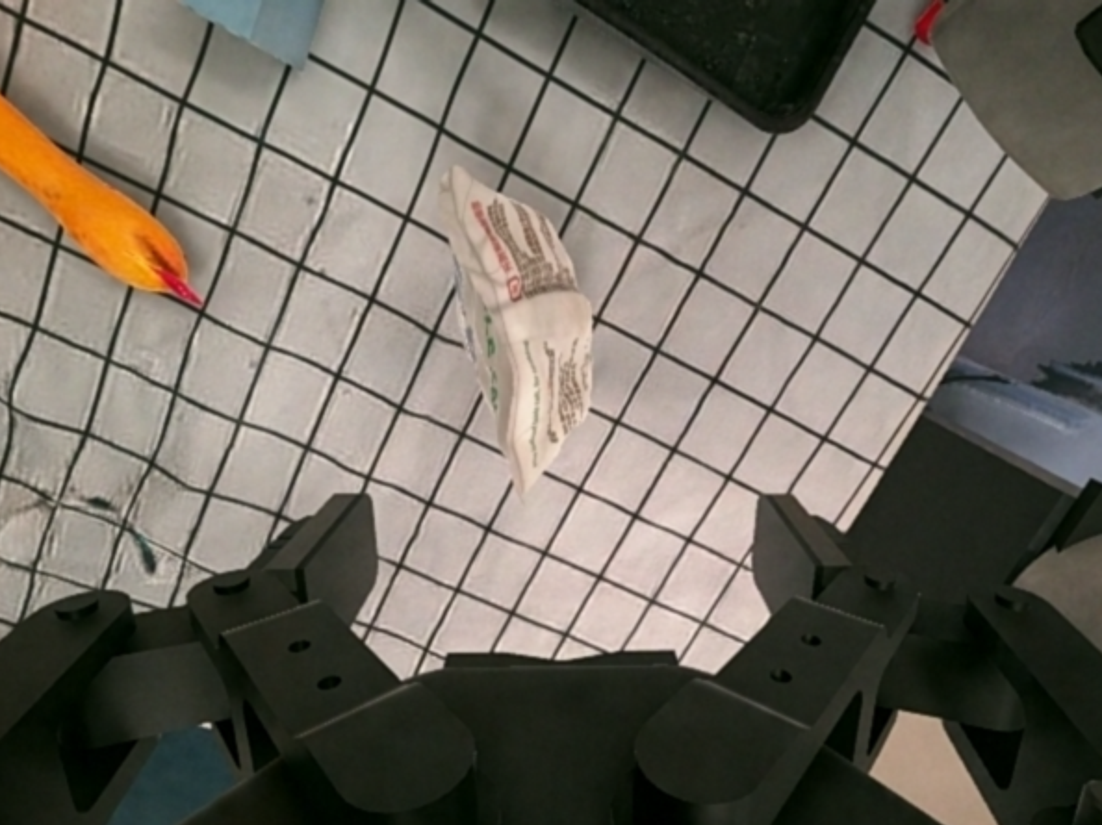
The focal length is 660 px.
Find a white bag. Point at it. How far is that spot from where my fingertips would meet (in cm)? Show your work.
Where the fingertips would meet: pixel (567, 522), depth ~ 15.5 cm
White bag: pixel (507, 282), depth ~ 22.5 cm
Ahead = object depth - fingertip depth = 22.5 - 15.5 = 7.0 cm
Right of the fingertips ~ -2.5 cm
Down from the fingertips ~ -7.3 cm
Distance = sqrt(ahead**2 + right**2 + down**2) = sqrt(7.0**2 + (-2.5)**2 + (-7.3)**2) = 10.4 cm
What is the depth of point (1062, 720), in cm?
7.8
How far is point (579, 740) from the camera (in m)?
0.073
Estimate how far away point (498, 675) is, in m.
0.083
